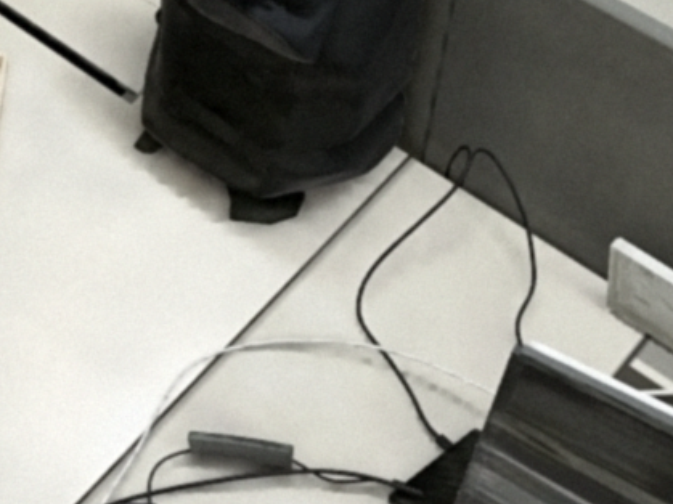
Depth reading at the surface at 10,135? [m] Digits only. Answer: 1.83
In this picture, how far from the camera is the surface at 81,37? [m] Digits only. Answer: 1.93
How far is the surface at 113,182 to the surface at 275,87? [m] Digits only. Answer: 0.28
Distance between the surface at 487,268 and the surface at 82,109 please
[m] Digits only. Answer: 0.58
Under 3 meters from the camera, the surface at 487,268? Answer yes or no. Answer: Yes.
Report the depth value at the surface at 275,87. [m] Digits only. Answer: 1.66
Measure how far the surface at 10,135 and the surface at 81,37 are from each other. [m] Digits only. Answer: 0.19
